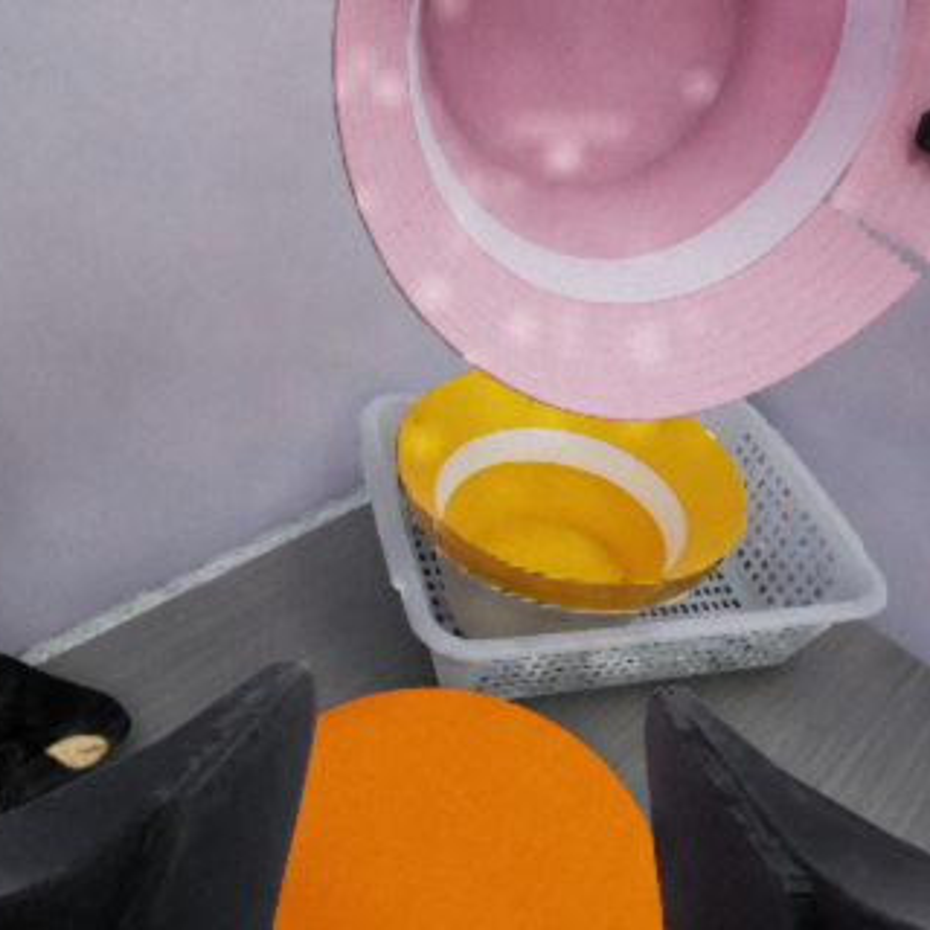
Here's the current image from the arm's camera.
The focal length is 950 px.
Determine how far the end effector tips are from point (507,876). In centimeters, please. Around 16.8 cm
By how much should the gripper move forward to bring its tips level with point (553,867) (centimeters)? Around 4.2 cm
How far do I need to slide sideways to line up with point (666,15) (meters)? Right 0.064 m
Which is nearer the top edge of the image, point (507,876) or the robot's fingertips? The robot's fingertips
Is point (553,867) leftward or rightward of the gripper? Right
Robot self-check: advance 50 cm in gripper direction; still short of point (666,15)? Nope
